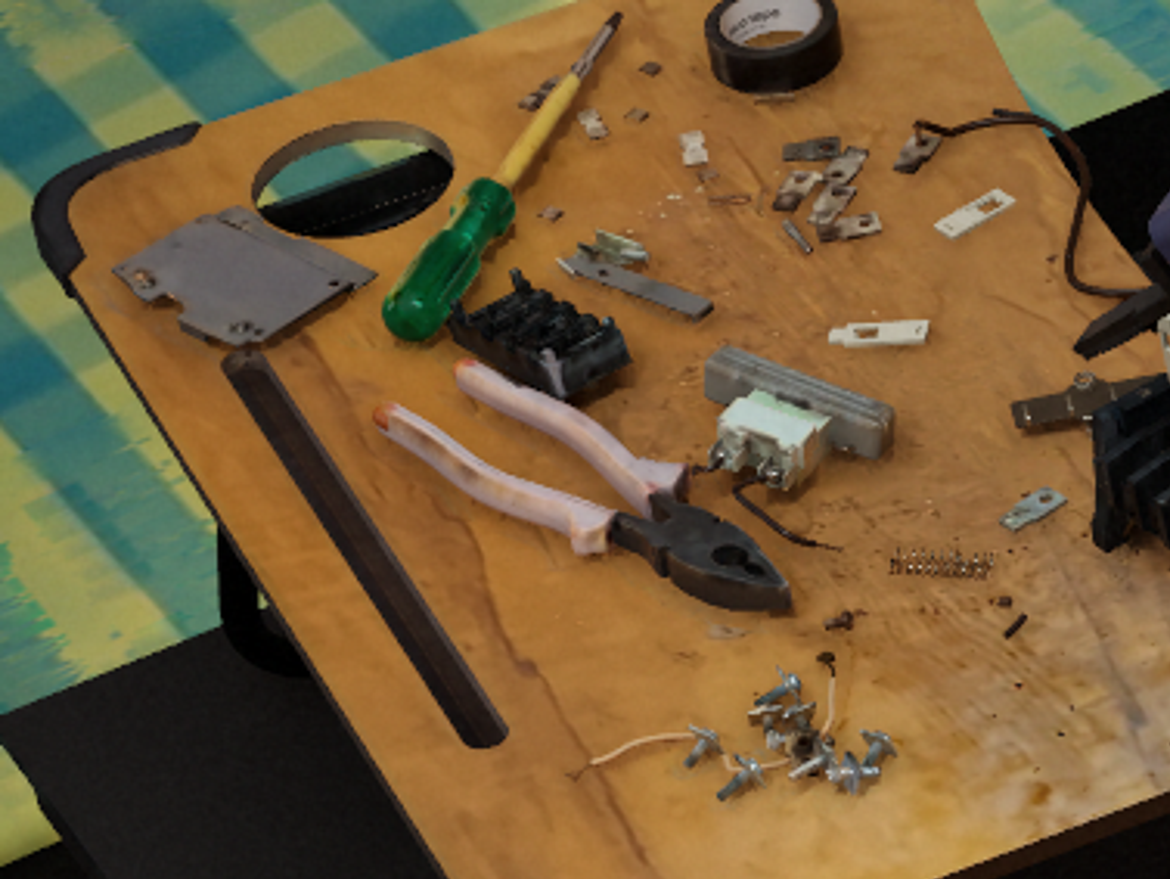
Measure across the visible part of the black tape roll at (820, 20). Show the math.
Actual size ≈ 5.5 cm
Edge pixels: (707, 46), (843, 46)
Apparent size = 843 − 707 = 136 px
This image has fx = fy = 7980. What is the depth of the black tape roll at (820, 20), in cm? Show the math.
Depth = focal length × actual size ÷ apparent size = 7980 × 5.5 ÷ 136 = 322.7 cm
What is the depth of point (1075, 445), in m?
3.044
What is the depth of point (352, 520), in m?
3.060
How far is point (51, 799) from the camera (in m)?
3.377
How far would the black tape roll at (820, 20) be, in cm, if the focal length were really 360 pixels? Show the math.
Depth = focal length × actual size ÷ apparent size = 360 × 5.5 ÷ 136 = 14.6 cm
